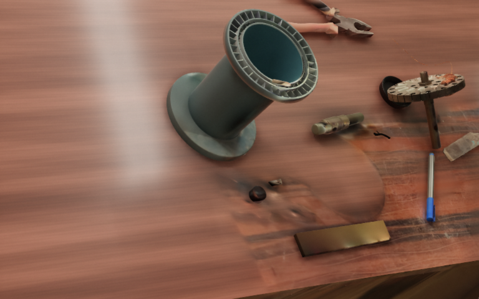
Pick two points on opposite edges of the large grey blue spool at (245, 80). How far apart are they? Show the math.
True size ~ 23.1 cm
Endpoints: (184, 141), (296, 30)
Size in pixels = sqrt((296 - 184)**2 + (141 - 30)**2) = 158 px
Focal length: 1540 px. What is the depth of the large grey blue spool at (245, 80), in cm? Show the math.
Distance from the camera = focal length * true size / size in pixels = 1540 * 23.1 / 158 = 225.2 cm
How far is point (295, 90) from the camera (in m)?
2.18
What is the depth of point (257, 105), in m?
2.21
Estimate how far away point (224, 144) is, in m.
2.27
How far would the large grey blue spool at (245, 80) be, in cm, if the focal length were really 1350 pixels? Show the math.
Distance from the camera = focal length * true size / size in pixels = 1350 * 23.1 / 158 = 197.4 cm
